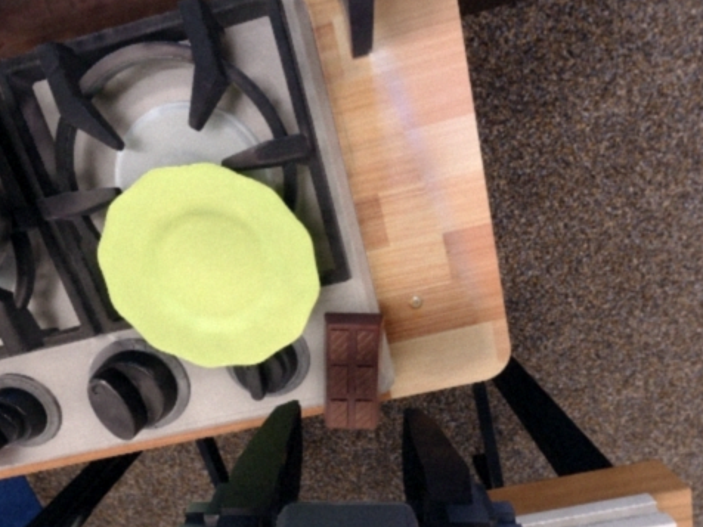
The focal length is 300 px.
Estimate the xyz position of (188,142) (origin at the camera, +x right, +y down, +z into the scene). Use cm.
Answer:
(-7.9, -5.9, 14.6)

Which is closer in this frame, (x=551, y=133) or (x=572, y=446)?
(x=572, y=446)

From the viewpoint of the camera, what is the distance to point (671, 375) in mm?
758

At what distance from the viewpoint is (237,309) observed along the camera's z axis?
147 millimetres

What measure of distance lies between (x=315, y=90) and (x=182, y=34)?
0.06 metres

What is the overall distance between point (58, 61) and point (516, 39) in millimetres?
756

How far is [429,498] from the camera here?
0.277ft

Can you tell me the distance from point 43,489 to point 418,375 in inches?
51.43

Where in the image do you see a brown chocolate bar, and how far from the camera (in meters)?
(347, 338), 0.159 meters

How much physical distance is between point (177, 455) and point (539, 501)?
37.77 inches

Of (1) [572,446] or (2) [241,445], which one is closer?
(1) [572,446]

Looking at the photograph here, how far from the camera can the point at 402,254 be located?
173mm

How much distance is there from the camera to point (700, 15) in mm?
579

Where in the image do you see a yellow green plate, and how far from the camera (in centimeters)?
[247, 256], 14.0 centimeters

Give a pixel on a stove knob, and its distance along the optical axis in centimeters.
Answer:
(135, 377), 17.0 centimeters

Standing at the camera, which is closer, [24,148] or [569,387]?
[24,148]

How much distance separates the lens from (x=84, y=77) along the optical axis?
134 millimetres

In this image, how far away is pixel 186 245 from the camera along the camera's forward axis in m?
0.14

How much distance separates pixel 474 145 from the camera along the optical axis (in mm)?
158

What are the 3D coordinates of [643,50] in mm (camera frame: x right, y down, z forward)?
(594, -434, 597)
